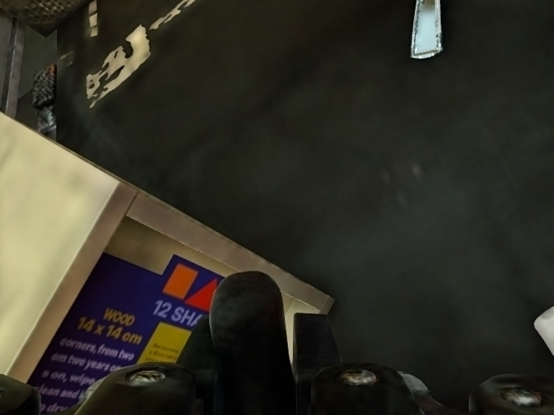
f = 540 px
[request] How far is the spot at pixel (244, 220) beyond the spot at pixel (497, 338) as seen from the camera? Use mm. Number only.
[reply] 98
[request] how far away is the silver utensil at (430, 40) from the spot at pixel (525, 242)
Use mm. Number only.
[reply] 122
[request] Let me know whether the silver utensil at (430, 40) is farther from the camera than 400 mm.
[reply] no
